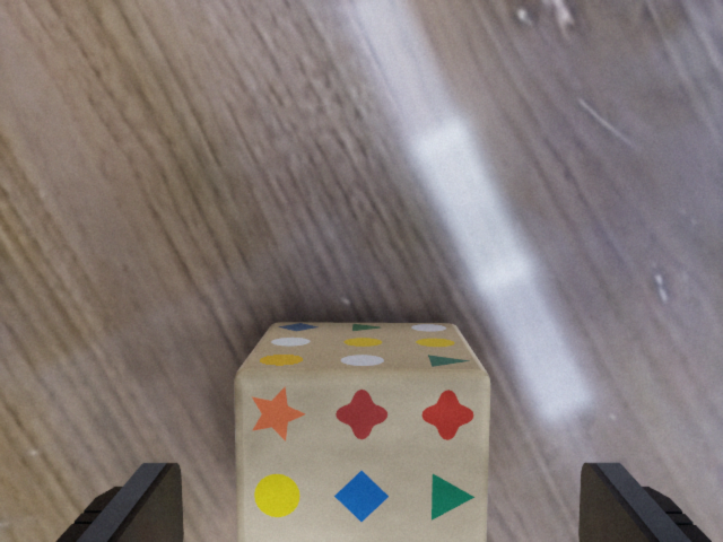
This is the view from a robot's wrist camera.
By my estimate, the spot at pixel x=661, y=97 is 194 mm from the camera.
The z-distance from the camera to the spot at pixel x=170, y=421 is 207 mm.
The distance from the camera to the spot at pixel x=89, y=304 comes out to 203 mm.
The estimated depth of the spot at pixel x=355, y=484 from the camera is 148 mm.
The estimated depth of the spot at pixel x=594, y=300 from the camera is 201 mm.
